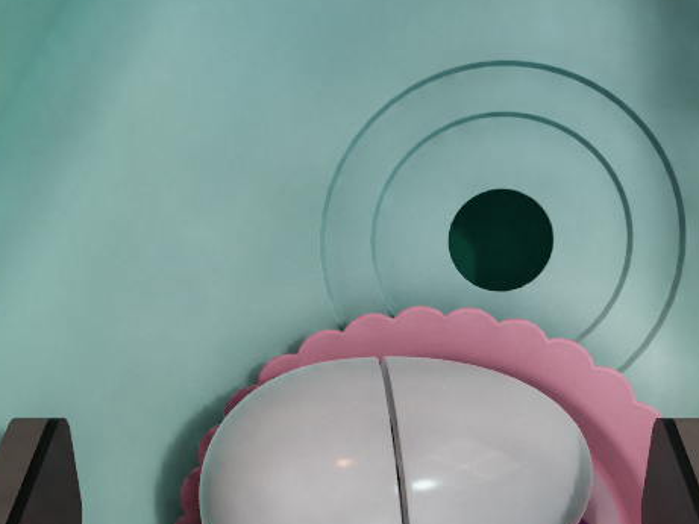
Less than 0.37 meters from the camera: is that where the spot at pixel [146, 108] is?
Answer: yes
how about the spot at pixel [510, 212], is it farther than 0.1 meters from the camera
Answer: yes
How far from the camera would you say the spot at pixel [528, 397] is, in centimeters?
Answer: approx. 17.2 centimeters
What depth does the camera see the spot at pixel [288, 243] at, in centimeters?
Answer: approx. 19.9 centimeters
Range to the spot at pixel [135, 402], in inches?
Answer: approx. 8.0 inches
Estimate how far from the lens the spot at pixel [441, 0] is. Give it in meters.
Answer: approx. 0.193 meters
